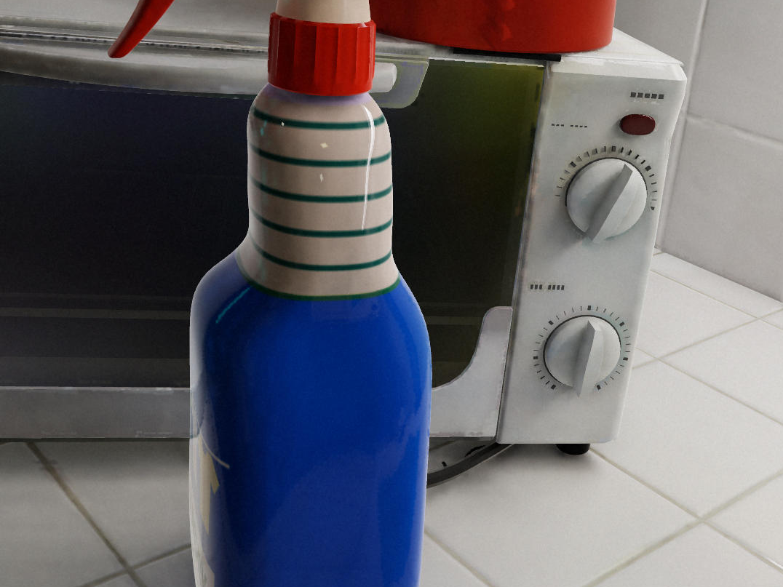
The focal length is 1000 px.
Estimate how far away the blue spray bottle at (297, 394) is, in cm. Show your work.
Real size ≈ 7.4 cm
Endpoints: (190, 394), (431, 395)
Size in the image = √((431 − 190)² + (395 − 394)²) = 241 px
Depth = focal length × real size / size in the image = 1000 × 7.4 / 241 = 30.7 cm
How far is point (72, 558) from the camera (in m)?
0.387
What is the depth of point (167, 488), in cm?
43.4
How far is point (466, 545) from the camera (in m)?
0.419
